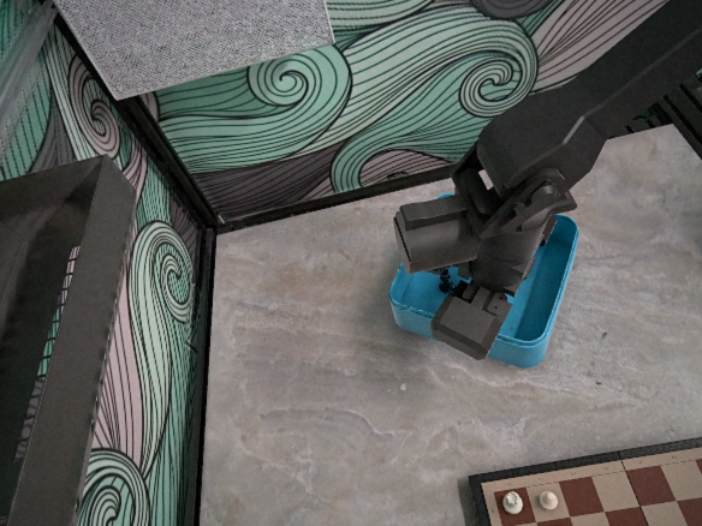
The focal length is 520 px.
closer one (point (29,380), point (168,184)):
Point (29,380)
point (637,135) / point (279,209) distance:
0.565 m
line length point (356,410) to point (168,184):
0.464 m
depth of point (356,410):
0.617 m
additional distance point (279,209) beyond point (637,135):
0.151 m
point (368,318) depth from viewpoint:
0.684 m
